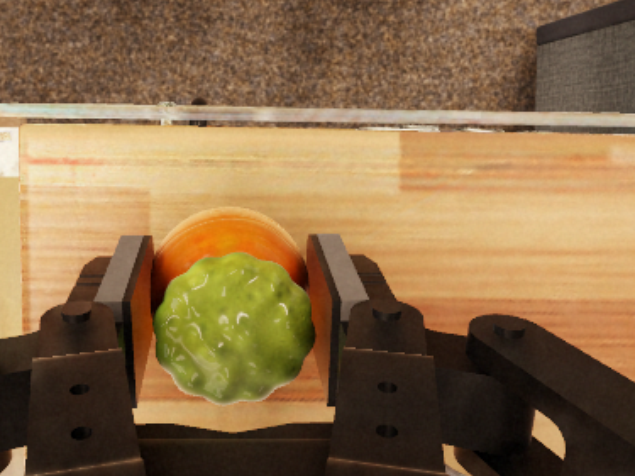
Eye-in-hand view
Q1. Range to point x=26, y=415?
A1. 108 mm

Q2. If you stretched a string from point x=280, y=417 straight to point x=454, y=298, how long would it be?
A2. 60 mm

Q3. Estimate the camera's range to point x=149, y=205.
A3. 187 mm

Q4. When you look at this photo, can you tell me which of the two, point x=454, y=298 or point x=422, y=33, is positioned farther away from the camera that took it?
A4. point x=422, y=33

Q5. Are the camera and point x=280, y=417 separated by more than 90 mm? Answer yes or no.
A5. yes

